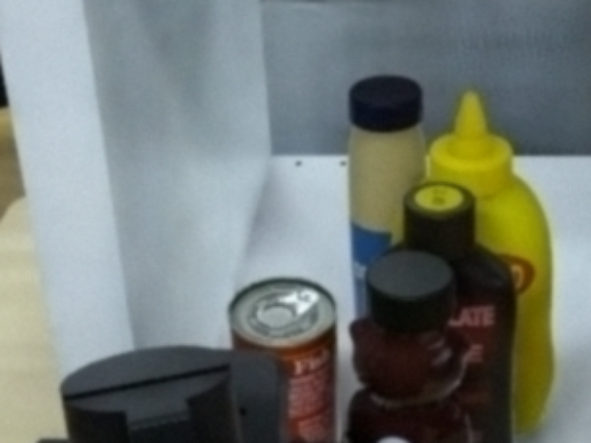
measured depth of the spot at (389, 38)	1139 mm
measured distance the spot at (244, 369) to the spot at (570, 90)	687 mm
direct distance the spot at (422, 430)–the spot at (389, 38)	595 mm
